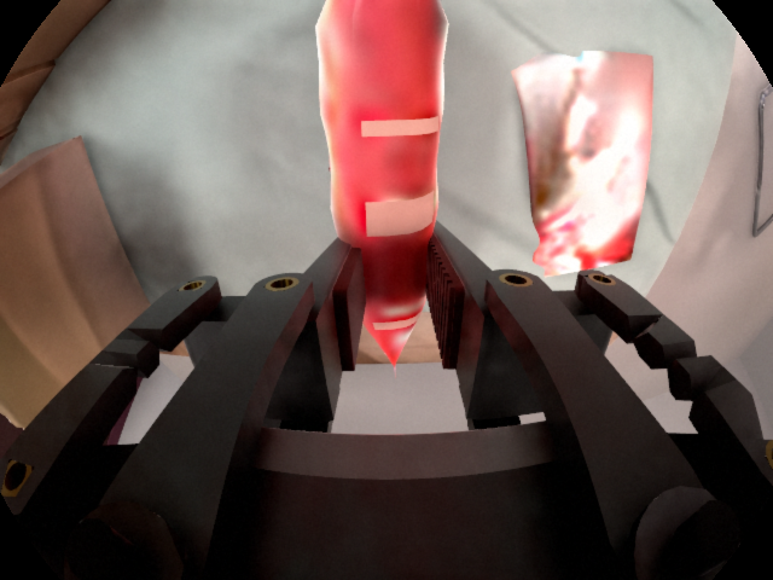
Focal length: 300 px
Would you say the red white packet at x=591, y=151 is left or right of the gripper?
=> right
tcp to the red white packet at x=591, y=151 along the approach axis, how far
In centimetres, please. Digits only.
=> 5.8
